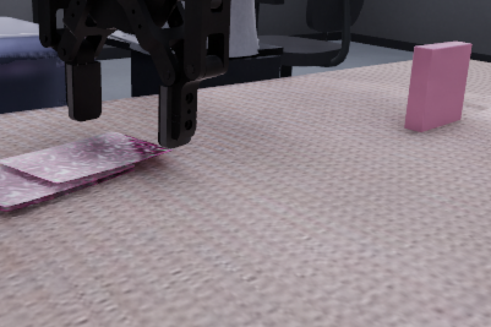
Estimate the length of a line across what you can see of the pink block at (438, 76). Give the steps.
Real size: about 6.9 cm
Edge pixels: (432, 128), (443, 42)
Size in pixels = sqrt((443 - 432)^2 + (128 - 42)^2) = 87 px
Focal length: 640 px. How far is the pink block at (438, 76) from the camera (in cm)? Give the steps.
Distance from the camera = focal length * real size / size in pixels = 640 * 6.9 / 87 = 50.8 cm
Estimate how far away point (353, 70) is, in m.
0.77
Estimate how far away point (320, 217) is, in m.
0.33
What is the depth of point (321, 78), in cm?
70.1
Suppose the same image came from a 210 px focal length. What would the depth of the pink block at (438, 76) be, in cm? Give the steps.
Distance from the camera = focal length * real size / size in pixels = 210 * 6.9 / 87 = 16.7 cm
